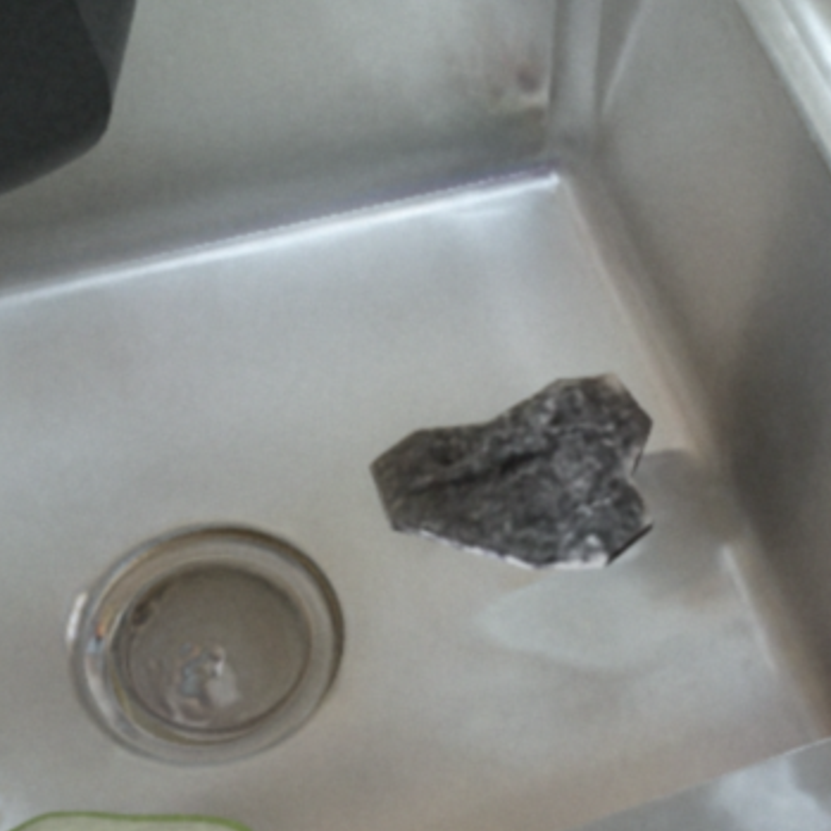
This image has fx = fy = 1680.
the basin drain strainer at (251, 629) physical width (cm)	8.5
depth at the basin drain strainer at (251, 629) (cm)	76.4
